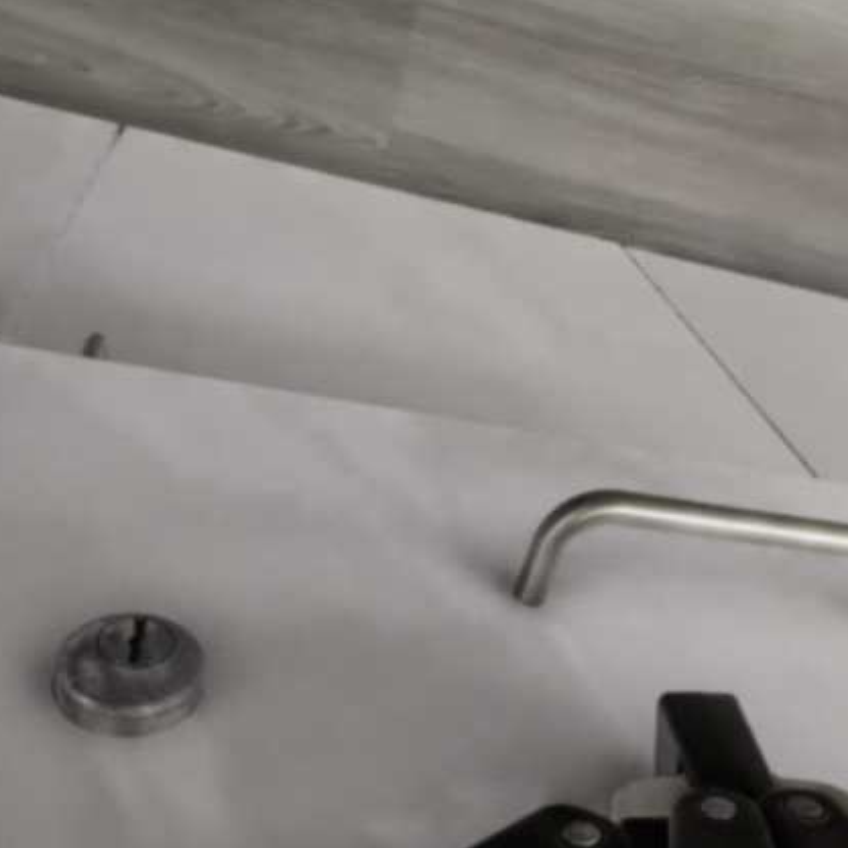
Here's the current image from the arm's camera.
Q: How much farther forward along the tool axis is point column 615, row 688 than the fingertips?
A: 2.3 centimetres
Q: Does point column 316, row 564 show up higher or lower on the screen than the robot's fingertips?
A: higher
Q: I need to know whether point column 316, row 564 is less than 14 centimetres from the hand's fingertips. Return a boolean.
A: true
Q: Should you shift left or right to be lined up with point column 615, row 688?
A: left
